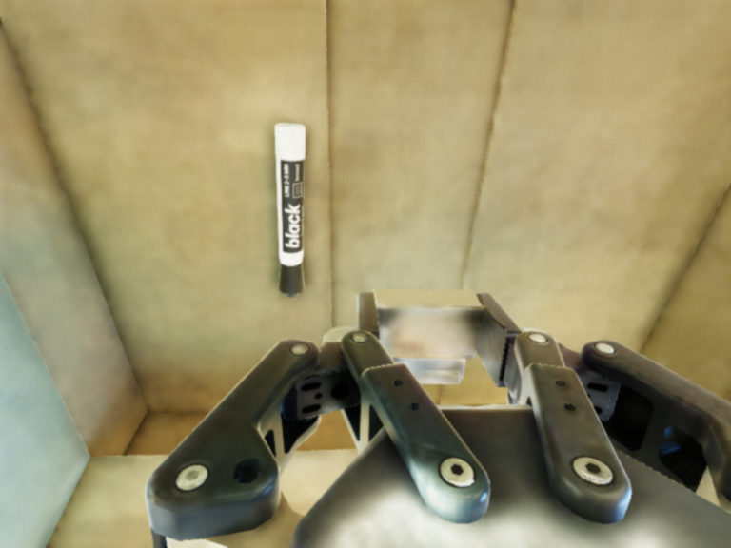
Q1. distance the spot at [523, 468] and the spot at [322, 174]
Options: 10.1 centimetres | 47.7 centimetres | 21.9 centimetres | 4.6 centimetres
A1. 21.9 centimetres

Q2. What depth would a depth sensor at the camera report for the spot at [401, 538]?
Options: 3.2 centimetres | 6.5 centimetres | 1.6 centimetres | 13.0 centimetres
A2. 6.5 centimetres

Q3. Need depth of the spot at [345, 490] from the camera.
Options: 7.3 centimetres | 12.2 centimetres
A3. 7.3 centimetres

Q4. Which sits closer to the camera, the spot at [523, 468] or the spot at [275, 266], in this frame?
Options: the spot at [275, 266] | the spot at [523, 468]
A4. the spot at [523, 468]

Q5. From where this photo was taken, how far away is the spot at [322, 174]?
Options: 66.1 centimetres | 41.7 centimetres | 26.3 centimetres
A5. 26.3 centimetres

